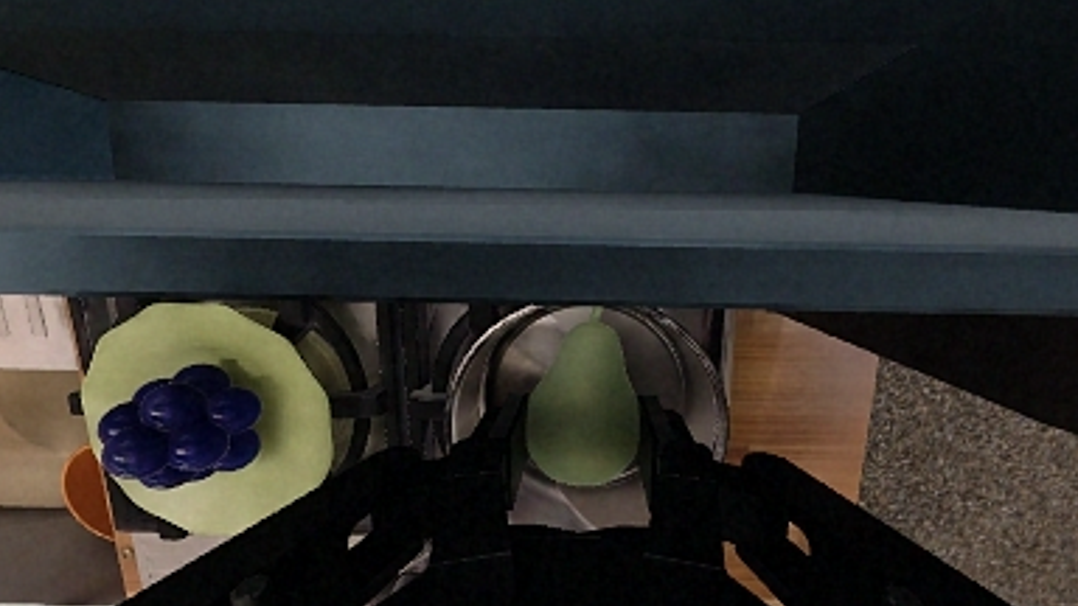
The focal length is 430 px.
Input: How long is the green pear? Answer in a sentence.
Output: Measured along its longest side, the green pear is about 2.1 inches.
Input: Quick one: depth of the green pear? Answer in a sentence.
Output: The green pear lies at roughly 5.2 inches from the camera.
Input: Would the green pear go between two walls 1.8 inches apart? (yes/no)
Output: yes
